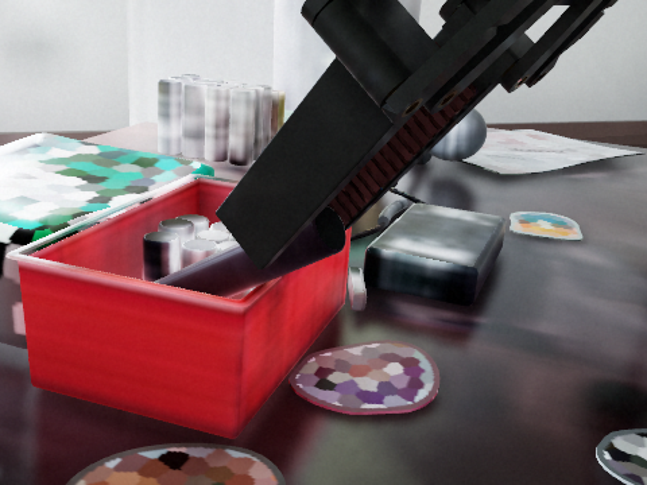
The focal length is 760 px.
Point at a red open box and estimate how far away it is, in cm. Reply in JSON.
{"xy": [174, 332], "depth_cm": 25.8}
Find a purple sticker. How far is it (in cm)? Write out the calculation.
Location: (411, 373)
Opposite edges: (288, 381), (439, 374)
Span in the image = √((439 − 288)² + (381 − 374)²) = 151 px
Physical span ≈ 6.4 cm
Distance from the camera = focal length × physical span / span in the image = 760 × 6.4 / 151 = 32.2 cm
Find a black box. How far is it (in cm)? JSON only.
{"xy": [444, 270], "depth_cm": 39.2}
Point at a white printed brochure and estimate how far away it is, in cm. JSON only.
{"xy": [538, 159], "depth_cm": 73.8}
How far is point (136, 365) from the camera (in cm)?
26.9
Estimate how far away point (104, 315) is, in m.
0.265
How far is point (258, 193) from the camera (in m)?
0.219
